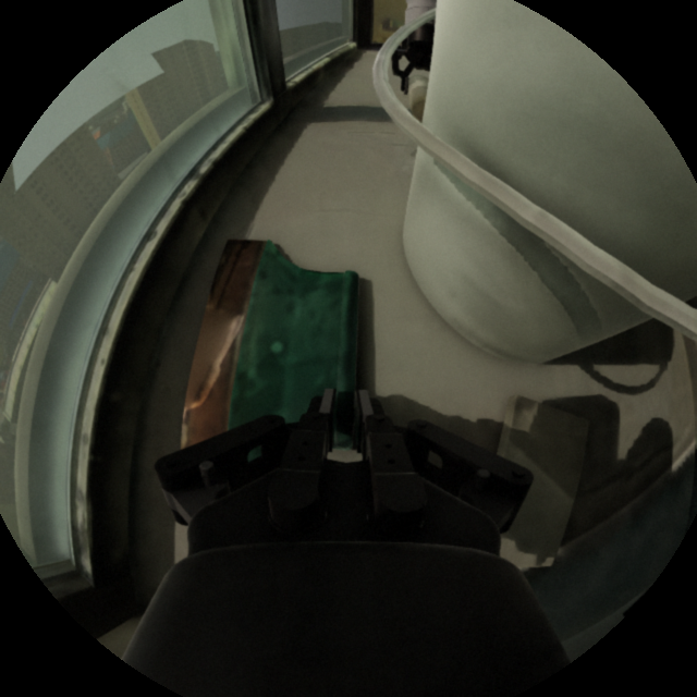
Question: How far back from pixel [465, 492] is pixel [188, 241] along the optical axis? Tell me briefly.
Answer: The additional distance from the camera to pixel [188, 241], beyond pixel [465, 492], is 5 inches.

Question: I want to know how far pixel [247, 448] is from the camera. Tell me briefly.
Answer: Looking through the camera, pixel [247, 448] is about 4 inches away.

Question: What's the distance from my viewpoint to pixel [505, 219]? Tell me briefly.
Answer: The z-distance from the camera to pixel [505, 219] is 4 inches.

Question: How far does pixel [260, 562] lie from the point of view of this shot? Tell me briefly.
Answer: From where the picture was taken, pixel [260, 562] is about 1 inch away.

Question: How far does pixel [630, 306] lie from the point of view of this shot? Tell me briefly.
Answer: Pixel [630, 306] is at a depth of 3 inches.

Question: How far does the camera sit from pixel [342, 296]? Tell me briefly.
Answer: The depth of pixel [342, 296] is 7 inches.

Question: How far are pixel [260, 562] and pixel [465, 492] from each other? Tell me briefly.
Answer: Taking depth into account, pixel [260, 562] and pixel [465, 492] are 3 inches apart.

